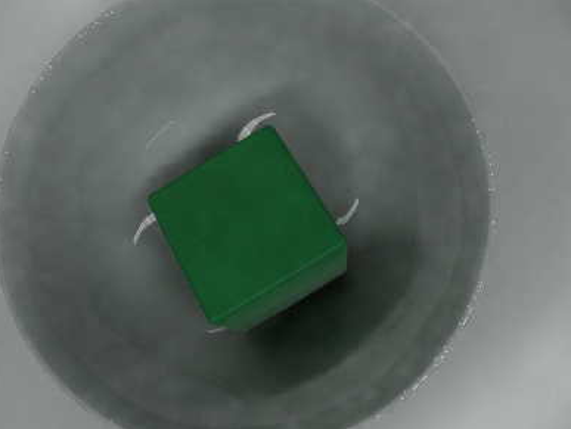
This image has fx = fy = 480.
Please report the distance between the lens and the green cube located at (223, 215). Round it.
15 cm.
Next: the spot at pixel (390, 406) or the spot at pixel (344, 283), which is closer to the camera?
The spot at pixel (390, 406).
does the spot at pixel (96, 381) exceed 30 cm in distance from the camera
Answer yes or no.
No.
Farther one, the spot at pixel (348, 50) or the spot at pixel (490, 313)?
The spot at pixel (490, 313).
